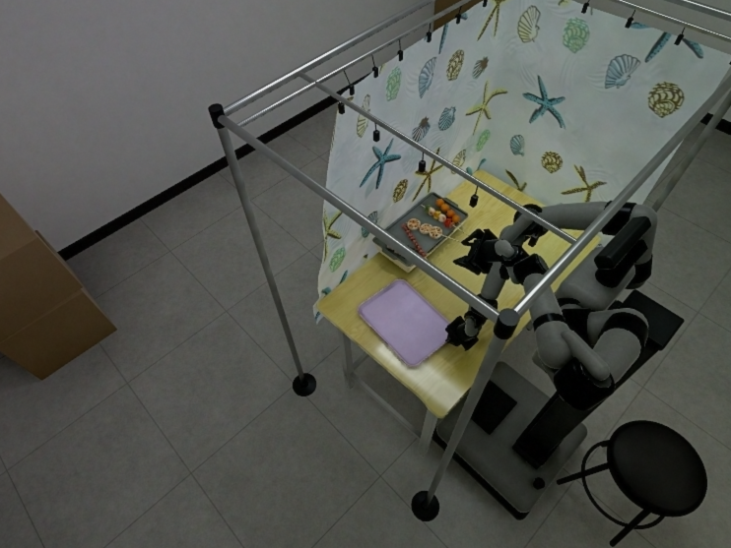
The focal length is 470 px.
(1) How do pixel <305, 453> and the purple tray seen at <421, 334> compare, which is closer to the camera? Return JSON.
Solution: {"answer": "purple tray seen at <421, 334>"}
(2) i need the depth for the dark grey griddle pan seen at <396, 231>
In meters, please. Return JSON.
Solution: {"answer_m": 1.86}
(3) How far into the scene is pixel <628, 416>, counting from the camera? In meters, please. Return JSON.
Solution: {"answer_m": 2.22}
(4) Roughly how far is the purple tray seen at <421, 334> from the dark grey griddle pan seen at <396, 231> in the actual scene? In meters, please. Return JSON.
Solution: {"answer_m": 0.44}
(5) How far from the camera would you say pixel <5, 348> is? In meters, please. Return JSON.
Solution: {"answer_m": 2.13}
